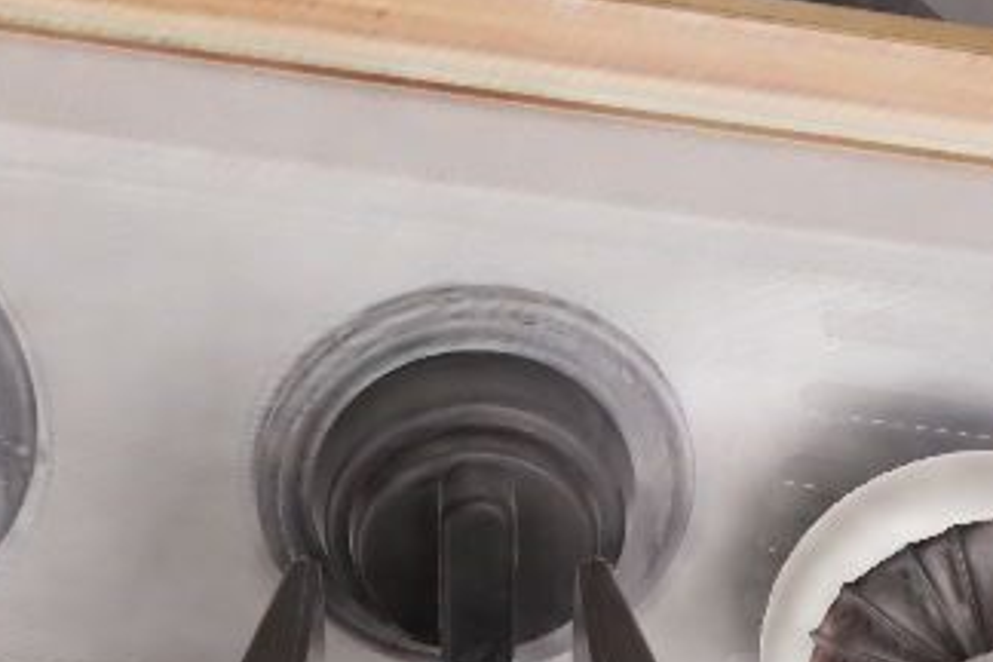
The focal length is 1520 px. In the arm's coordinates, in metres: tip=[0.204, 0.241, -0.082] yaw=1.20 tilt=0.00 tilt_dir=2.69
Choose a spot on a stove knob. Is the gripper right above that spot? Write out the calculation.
Stove knob: pixel (430, 547)
Spot straight below the gripper: (449, 565)
Gap right in the picture ≈ -0.002 m
Gap up in the picture ≈ -0.002 m
Picture right, in the arm's axes = (cos(yaw), sin(yaw)) = (cos(1.20), sin(1.20)) = (0.362, 0.932)
Picture up, in the arm's axes = (-sin(yaw), cos(yaw)) = (-0.932, 0.362)
Move = gap right × picture right + gap up × picture up = -0.002 × (0.362, 0.932) + (-0.002) × (-0.932, 0.362) = (0.001, -0.003) m
Target = tip + move = (0.204, 0.241) + (0.001, -0.003) = (0.205, 0.238) m
Distance to move = √(0.001² + (-0.003)²) = 0.003 m
Lined up (within 0.02 m)? 0.003 < 0.02, so yes
